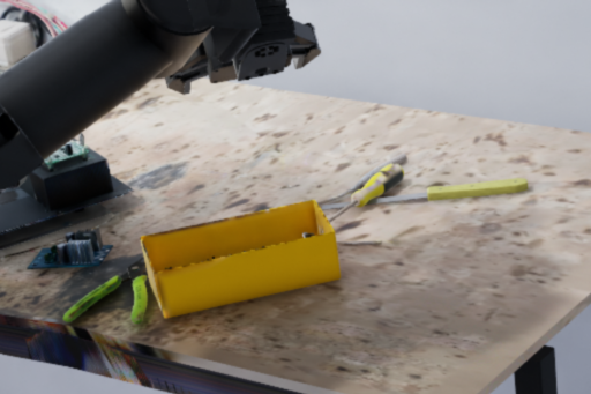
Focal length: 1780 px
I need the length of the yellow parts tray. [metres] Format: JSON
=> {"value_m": 0.19}
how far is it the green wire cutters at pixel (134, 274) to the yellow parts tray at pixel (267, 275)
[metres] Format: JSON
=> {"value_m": 0.16}
